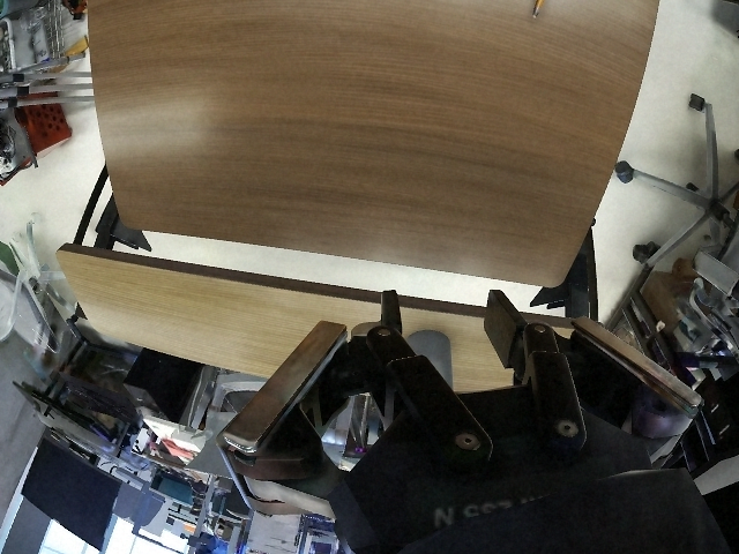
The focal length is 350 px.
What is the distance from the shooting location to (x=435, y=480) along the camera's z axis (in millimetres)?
65

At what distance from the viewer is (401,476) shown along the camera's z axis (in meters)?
0.068

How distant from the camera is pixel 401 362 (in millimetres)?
97

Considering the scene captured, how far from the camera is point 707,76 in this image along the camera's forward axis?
646 millimetres

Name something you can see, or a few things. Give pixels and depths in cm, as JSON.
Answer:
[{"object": "office chair", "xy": [708, 256], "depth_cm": 57.5}]

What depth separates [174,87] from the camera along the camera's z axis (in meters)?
0.305

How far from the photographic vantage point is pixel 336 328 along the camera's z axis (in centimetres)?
11.7

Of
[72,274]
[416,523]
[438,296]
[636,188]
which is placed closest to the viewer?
[416,523]

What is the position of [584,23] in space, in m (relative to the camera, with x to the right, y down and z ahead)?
(0.203, -0.238, 0.225)

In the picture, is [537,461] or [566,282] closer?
[537,461]

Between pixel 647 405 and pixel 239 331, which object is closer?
pixel 647 405

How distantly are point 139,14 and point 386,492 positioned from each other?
45.9 cm

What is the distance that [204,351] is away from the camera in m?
0.371

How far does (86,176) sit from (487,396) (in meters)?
1.745

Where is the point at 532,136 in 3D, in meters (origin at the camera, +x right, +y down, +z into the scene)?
(0.164, -0.141, 0.307)

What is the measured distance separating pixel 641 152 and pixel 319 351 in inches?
50.97

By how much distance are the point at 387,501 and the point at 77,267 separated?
43.0 cm

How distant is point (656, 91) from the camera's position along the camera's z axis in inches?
29.32
